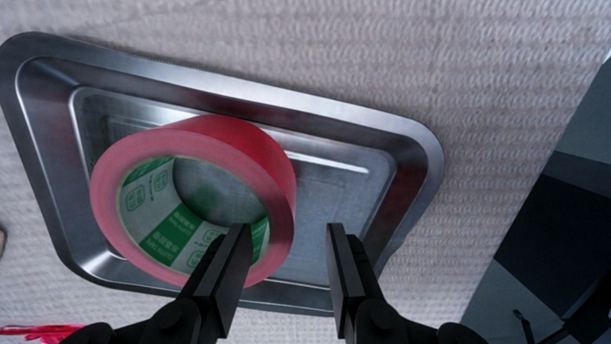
When you look at this photo, can you tell me which of the two, pixel column 211, row 174 or the red feather at column 51, row 341, is positioned farther away from the camera that took it?
red feather at column 51, row 341
When you look at this photo, can you tell me which of the two, pixel column 286, row 220 or pixel column 441, row 159, is positioned farther away from the camera that took it?
pixel column 441, row 159
When you look at this photo, can you tell me which of the two, pixel column 43, row 124 or pixel column 126, row 329, is positioned farther away from the camera that took it?
pixel column 43, row 124
When you look at this photo, can you tell me which of the two, pixel column 208, row 134 or the red tape roll at column 145, row 236, is positioned farther away from the camera that took it?
red tape roll at column 145, row 236
What's the camera depth reading for pixel column 425, row 137, in centimetres? A rough figure will do. Just the number.
11
Distance between the red feather at column 51, row 341 and the red tape roll at column 145, row 236 please
Give it in centimetres. A rough figure will do. Just the number.
26
